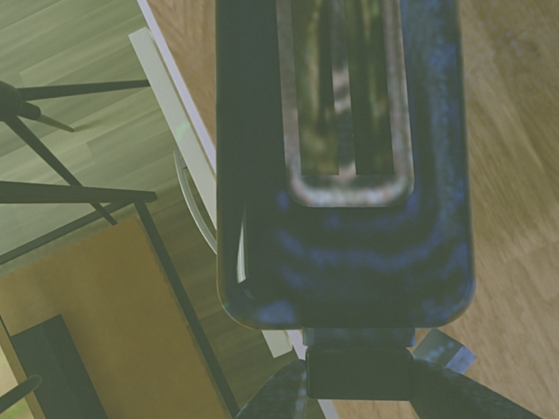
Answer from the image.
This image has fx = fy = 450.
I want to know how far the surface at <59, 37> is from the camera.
~49.8 inches
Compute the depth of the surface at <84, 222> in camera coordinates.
~44.3 inches
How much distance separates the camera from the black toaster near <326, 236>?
~5.9 inches
